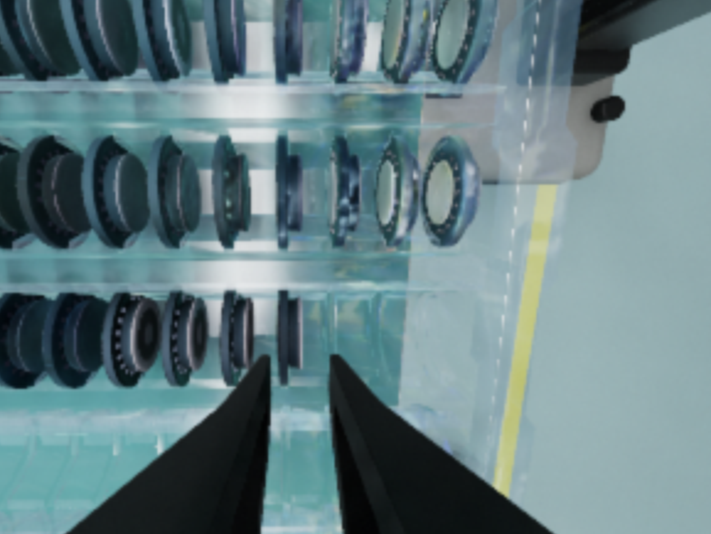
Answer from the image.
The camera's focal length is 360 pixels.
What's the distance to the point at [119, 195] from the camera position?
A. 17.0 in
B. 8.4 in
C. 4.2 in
C
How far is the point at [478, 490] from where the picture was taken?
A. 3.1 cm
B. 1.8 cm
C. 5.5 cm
C
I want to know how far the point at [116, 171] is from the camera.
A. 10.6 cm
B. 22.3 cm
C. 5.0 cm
A
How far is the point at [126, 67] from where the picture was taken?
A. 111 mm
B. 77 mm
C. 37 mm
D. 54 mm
A
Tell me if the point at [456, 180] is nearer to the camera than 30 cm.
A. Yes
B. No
A
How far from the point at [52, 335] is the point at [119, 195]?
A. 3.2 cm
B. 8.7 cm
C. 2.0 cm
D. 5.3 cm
D
